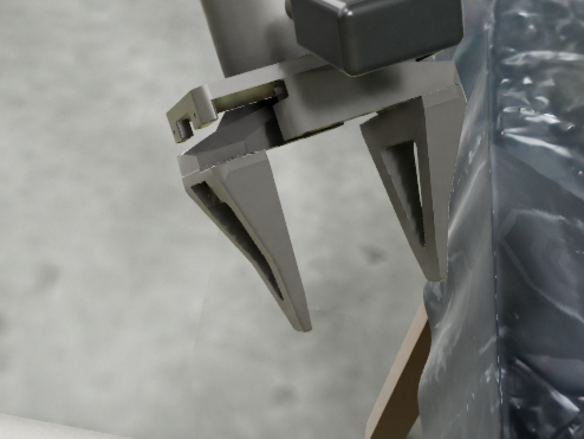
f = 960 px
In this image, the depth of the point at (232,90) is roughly 347 millimeters.
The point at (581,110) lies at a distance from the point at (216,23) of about 247 millimeters.
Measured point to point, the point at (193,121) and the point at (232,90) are 21 millimeters apart.
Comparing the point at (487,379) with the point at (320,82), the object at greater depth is the point at (487,379).
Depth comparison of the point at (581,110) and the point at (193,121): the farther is the point at (581,110).
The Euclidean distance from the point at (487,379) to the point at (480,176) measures 117 millimeters.
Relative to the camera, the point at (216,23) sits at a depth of 372 millimeters.
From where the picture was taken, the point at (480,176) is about 523 millimeters away.
